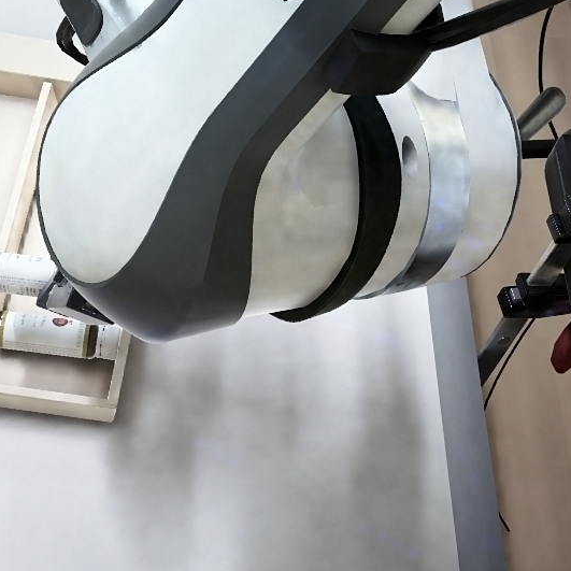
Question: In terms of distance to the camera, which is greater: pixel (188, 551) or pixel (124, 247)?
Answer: pixel (188, 551)

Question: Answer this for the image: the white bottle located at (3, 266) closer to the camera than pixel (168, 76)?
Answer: no

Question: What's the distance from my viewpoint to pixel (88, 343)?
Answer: 28.0 inches

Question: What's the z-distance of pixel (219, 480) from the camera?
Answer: 27.7 inches

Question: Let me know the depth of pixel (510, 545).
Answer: 58.3 inches

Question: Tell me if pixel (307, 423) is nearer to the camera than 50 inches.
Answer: yes

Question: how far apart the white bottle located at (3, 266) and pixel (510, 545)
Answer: 39.9 inches

